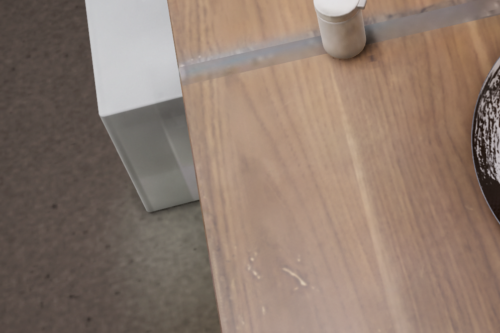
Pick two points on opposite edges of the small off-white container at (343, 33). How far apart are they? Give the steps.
True size ≈ 3.2 cm
Endpoints: (321, 37), (364, 31)
Apparent size = √((364 − 321)² + (37 − 31)²) = 43 px
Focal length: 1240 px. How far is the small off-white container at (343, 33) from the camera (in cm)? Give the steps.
Depth = focal length × true size / apparent size = 1240 × 3.2 / 43 = 92.3 cm
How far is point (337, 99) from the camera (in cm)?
90.0
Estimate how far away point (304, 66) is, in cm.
92.0
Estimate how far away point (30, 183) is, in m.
1.96
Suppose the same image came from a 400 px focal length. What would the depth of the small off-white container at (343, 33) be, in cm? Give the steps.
Depth = focal length × true size / apparent size = 400 × 3.2 / 43 = 29.8 cm
